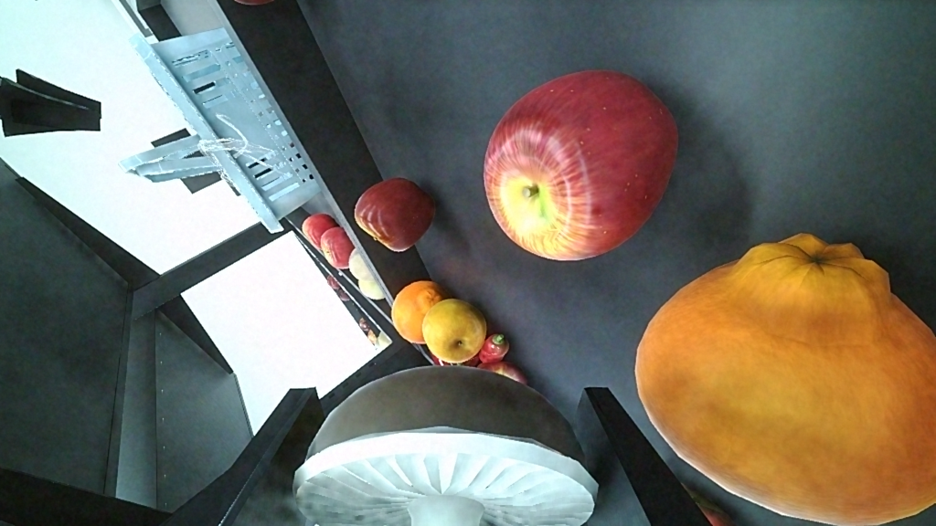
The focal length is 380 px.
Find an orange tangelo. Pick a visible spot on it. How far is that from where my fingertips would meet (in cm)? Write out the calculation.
Where the fingertips would meet: at (449, 411), depth ≈ 10.0 cm
Orange tangelo: at (849, 407), depth ≈ 10.8 cm
Forward = object depth - fingertip depth = 10.8 - 10.0 = 0.8 cm
Right of the fingertips ≈ 11.3 cm
Down from the fingertips ≈ 0.2 cm
Distance = √(forward² + right² + down²) = √(0.8² + 11.3² + 0.2²) = 11.3 cm
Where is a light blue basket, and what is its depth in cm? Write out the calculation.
Location: (236, 121)
Opposite edges: (134, 176), (260, 101)
Apparent size = √((260 - 134)² + (176 - 101)²) = 147 px
Physical size ≈ 18.3 cm
Distance = focal length · physical size / apparent size = 380 · 18.3 / 147 = 47.3 cm
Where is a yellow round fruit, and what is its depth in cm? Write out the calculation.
Location: (457, 329)
Opposite edges: (431, 307), (477, 352)
Apparent size = √((477 - 431)² + (352 - 307)²) = 64 px
Physical size ≈ 8.4 cm
Distance = focal length · physical size / apparent size = 380 · 8.4 / 64 = 49.9 cm
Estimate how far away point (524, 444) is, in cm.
6.8
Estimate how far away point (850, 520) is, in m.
0.120
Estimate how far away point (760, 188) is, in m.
0.158
